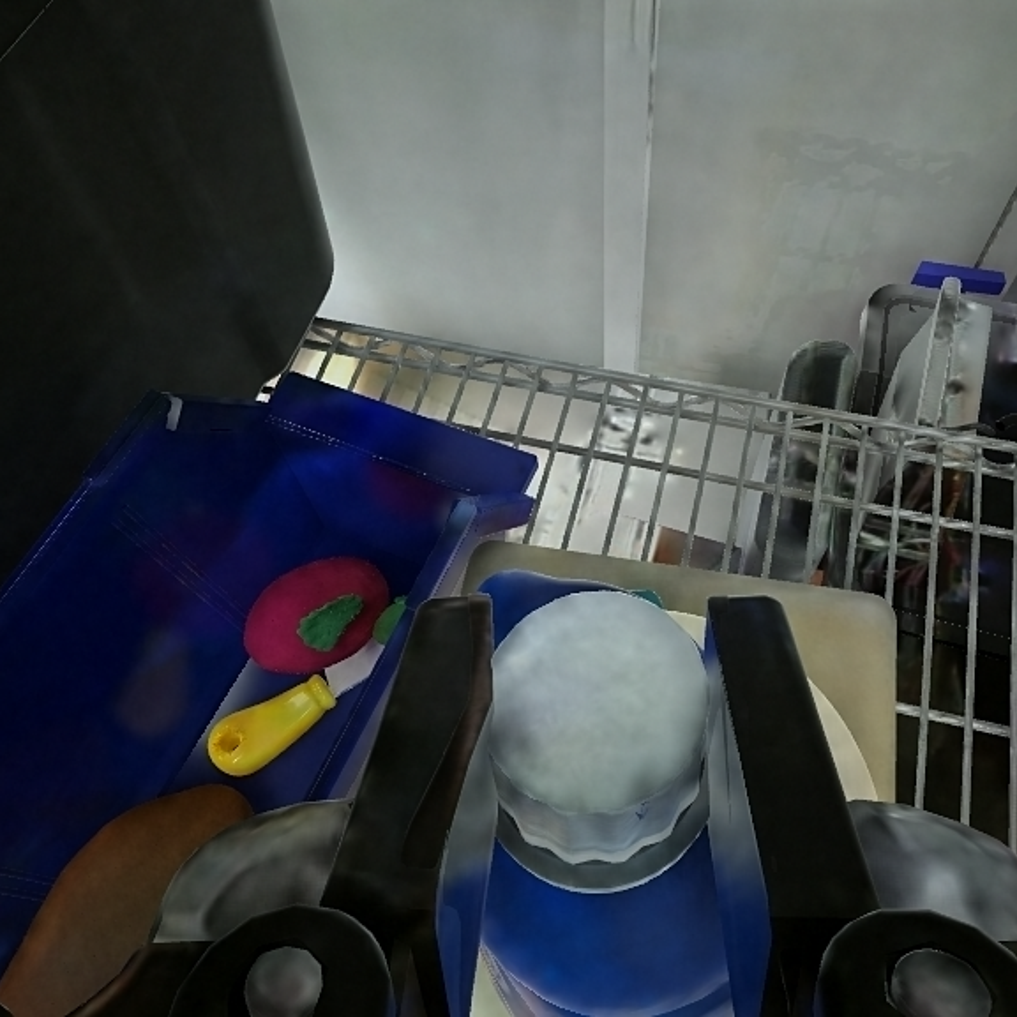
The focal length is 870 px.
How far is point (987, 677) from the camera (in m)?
0.758
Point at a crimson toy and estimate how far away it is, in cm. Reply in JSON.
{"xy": [320, 636], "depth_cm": 35.2}
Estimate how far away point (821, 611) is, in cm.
30.0
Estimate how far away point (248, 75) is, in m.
0.367
